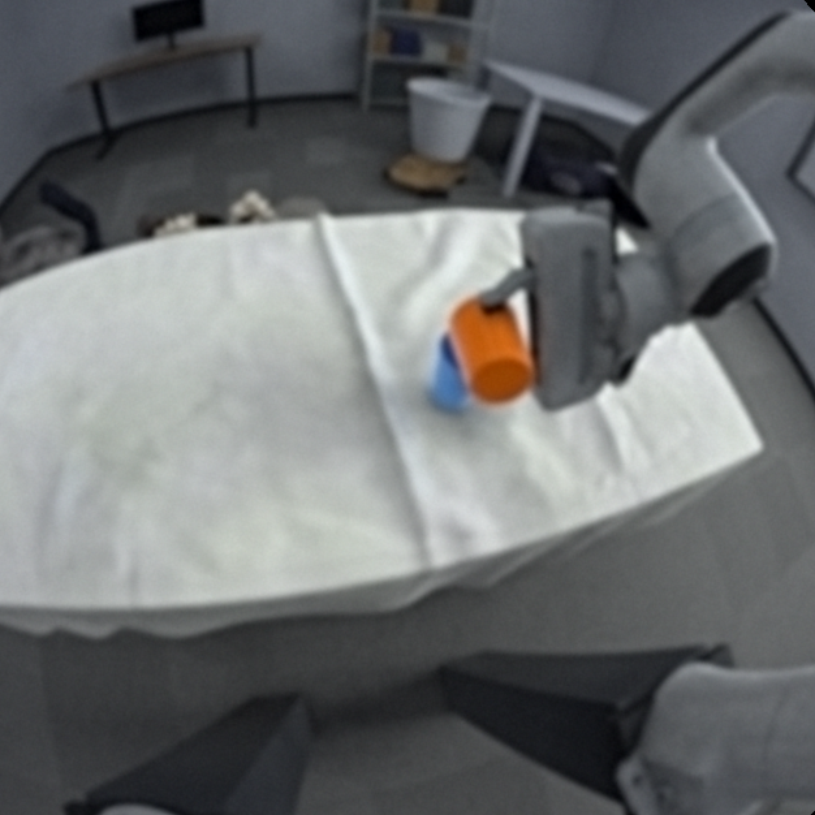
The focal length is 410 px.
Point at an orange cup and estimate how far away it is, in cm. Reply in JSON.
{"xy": [499, 335], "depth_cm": 29.9}
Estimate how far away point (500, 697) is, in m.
0.536
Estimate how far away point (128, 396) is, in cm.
43.8
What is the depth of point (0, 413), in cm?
40.2
